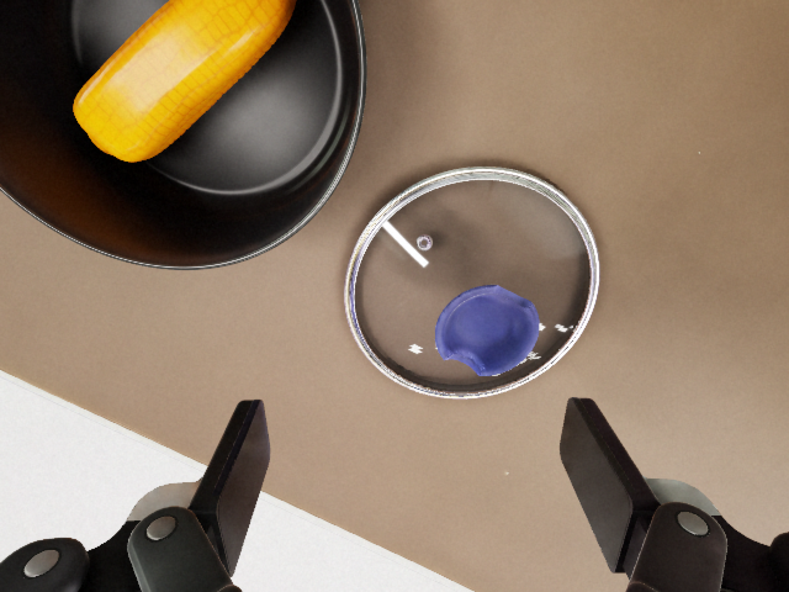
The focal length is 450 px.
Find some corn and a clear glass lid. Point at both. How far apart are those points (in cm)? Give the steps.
Corn: pixel (136, 91), depth ~ 21.6 cm
Clear glass lid: pixel (435, 284), depth ~ 28.4 cm
Offset across the image ~ 17.4 cm
Depth offset = 28.4 - 21.6 = 6.8 cm
Total distance = sqrt(offset across the image**2 + depth offset**2) = sqrt(17.4**2 + 6.8**2) = 18.7 cm
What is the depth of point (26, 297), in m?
0.303
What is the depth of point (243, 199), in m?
0.277
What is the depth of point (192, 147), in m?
0.264
